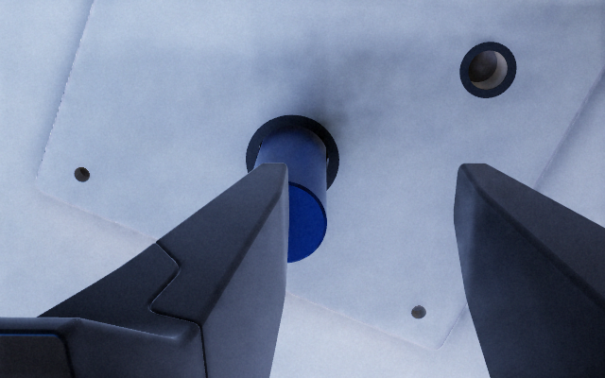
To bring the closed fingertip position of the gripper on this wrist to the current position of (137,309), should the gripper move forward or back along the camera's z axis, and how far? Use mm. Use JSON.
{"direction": "back", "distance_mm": 49}

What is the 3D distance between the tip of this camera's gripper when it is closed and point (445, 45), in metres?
0.057

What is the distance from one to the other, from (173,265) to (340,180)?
0.316 ft

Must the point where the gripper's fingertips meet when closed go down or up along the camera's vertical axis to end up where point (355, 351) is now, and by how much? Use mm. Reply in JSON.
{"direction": "down", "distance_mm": 44}

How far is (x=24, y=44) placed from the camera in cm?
16.3

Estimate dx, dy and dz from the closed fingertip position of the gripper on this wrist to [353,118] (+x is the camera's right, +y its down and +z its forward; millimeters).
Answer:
(1, -17, 48)

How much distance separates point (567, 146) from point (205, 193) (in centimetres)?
8.9

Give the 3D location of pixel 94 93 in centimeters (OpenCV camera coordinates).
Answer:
(-4.8, -2.2, 15.8)

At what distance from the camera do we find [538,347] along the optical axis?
76 mm

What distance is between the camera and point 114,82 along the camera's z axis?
157mm

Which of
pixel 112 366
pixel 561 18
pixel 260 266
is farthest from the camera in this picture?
pixel 561 18

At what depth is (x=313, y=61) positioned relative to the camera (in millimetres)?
154

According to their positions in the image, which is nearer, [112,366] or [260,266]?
[112,366]

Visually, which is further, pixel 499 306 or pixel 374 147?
pixel 374 147

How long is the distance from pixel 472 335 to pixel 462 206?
0.309ft

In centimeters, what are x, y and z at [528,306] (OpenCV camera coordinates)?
(2.6, 1.3, 7.8)

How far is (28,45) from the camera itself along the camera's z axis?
16.3 centimetres

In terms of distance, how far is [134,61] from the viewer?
155 millimetres

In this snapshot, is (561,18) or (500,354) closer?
(500,354)

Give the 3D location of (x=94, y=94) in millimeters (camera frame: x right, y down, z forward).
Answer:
(-48, -22, 158)

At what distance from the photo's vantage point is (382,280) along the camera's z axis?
17.1 centimetres

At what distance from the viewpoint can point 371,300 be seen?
0.568 feet

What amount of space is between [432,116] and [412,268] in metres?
0.039

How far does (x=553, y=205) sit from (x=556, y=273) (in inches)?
0.70

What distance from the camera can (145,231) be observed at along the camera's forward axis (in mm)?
169

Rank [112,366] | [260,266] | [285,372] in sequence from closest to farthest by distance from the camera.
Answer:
[112,366] → [260,266] → [285,372]

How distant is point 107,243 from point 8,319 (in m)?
0.148
